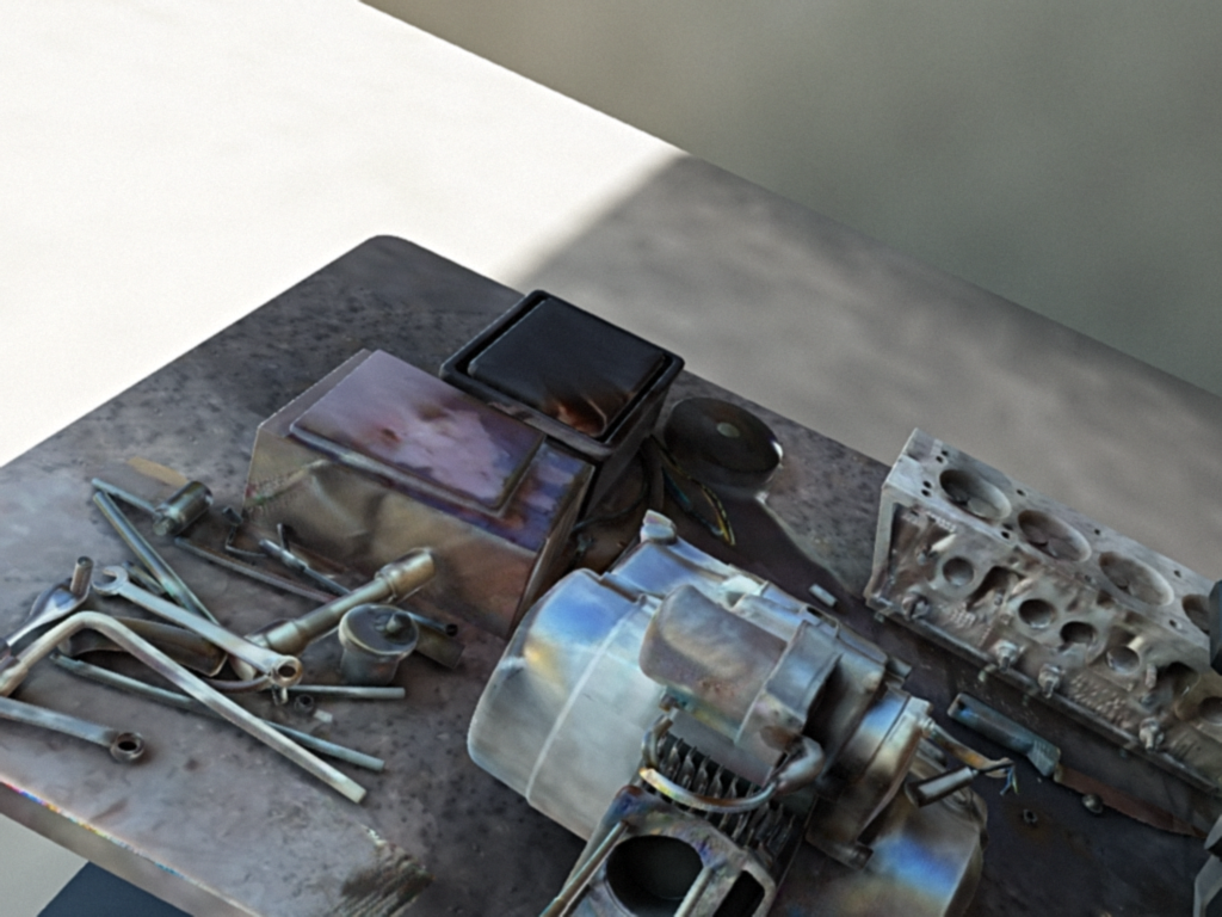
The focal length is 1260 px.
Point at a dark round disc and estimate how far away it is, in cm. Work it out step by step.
Pixel: (704, 423)
Endpoints: (668, 415), (775, 469)
Span in the image = sqrt((775 - 668)^2 + (469 - 415)^2) = 120 px
Actual span: about 11.7 cm
Distance from the camera = focal length * actual span / span in the image = 1260 * 11.7 / 120 = 122.8 cm
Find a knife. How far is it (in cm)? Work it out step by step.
Pixel: (1016, 732)
Endpoints: (953, 702), (1173, 832)
Span in the image = sqrt((1173 - 953)^2 + (832 - 702)^2) = 256 px
Actual span: about 19.9 cm
Distance from the camera = focal length * actual span / span in the image = 1260 * 19.9 / 256 = 97.9 cm
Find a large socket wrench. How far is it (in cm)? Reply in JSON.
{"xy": [296, 635], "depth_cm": 84.8}
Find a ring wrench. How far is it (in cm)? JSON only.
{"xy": [39, 713], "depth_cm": 75.7}
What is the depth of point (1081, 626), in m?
1.089
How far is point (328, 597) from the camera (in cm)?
91.1
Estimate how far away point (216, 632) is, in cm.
83.2
